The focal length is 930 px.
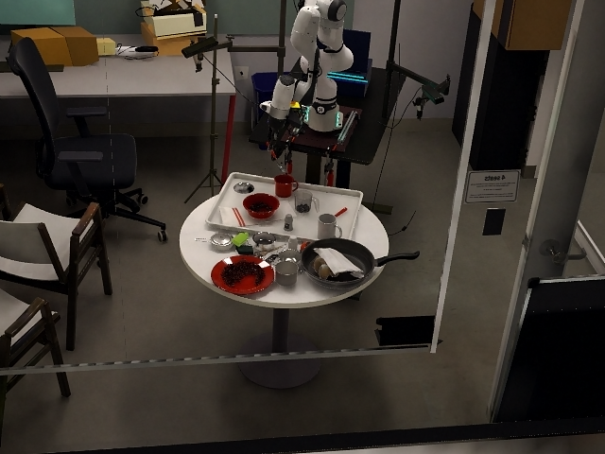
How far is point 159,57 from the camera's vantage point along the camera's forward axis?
554.4 centimetres

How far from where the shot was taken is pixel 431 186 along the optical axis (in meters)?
5.872

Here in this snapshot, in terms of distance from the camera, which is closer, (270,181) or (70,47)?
(270,181)

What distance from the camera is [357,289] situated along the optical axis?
3.810 meters

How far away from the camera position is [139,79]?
527.9cm

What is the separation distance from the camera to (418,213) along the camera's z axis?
5.612 metres

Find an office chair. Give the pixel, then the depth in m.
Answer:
(91, 173), 4.912 m

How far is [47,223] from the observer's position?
4.640 meters

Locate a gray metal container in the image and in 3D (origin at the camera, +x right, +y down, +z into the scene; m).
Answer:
(287, 272), at (-0.061, 0.189, 3.846)

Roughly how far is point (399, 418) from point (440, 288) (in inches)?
35.09

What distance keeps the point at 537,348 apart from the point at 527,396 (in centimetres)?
29.3

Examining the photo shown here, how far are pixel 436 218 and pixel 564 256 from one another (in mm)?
2012

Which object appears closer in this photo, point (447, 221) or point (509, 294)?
point (509, 294)

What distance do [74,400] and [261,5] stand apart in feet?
9.202

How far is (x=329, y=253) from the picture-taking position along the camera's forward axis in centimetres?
380.6

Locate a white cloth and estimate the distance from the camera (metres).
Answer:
(342, 263), 3.785 metres

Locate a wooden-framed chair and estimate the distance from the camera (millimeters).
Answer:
(47, 259), 4208 millimeters

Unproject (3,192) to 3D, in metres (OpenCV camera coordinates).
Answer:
(-1.449, -0.167, 4.507)

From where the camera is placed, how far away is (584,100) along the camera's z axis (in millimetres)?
3293

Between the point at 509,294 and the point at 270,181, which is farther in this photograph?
the point at 509,294

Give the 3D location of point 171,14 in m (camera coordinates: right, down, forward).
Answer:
(-0.767, -1.243, 5.452)
